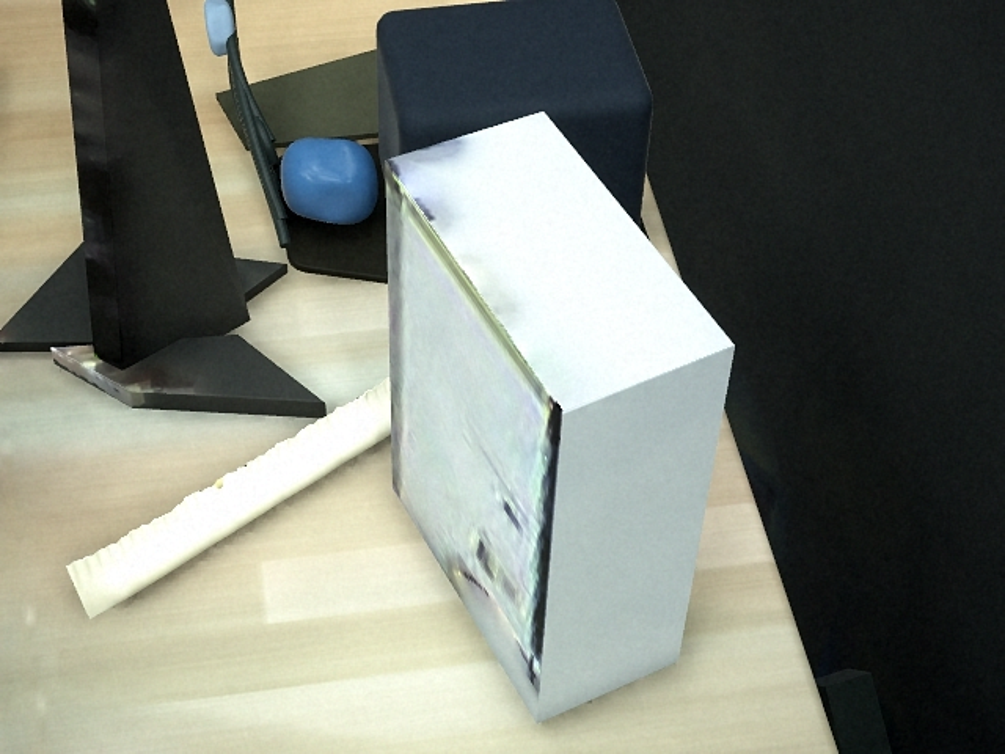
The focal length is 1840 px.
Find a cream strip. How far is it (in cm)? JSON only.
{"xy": [140, 553], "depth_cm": 64.2}
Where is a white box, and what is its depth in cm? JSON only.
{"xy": [622, 374], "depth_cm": 50.6}
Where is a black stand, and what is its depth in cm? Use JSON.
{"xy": [153, 248], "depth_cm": 67.6}
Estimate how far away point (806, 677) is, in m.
0.63
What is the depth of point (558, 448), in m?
0.51
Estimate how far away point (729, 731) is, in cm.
61.6
